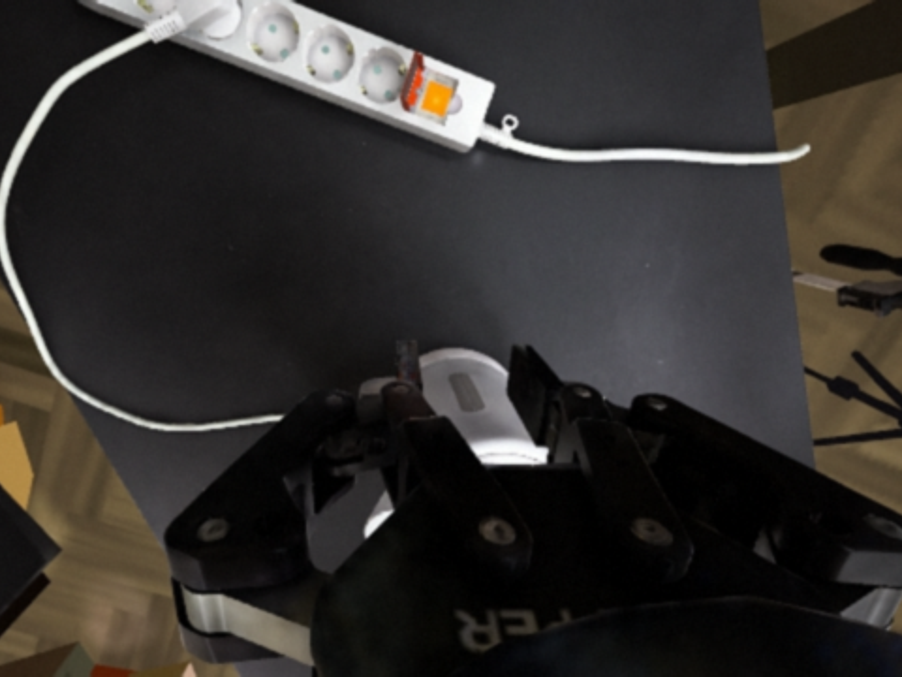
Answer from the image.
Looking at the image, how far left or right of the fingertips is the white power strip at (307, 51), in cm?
left by 8.6cm

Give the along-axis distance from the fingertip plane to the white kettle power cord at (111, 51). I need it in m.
0.210m

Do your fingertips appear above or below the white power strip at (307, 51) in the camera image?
below

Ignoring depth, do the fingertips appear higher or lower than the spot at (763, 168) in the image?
lower

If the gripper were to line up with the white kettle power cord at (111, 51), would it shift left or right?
left

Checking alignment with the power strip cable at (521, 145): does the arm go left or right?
right

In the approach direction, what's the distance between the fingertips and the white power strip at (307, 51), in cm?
24.7cm

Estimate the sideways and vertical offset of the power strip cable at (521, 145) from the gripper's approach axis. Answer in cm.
right by 8.6cm, then up by 8.6cm

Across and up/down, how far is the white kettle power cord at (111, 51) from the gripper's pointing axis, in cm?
left by 21.5cm, then up by 14.4cm

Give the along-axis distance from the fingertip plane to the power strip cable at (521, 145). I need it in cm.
24.1cm

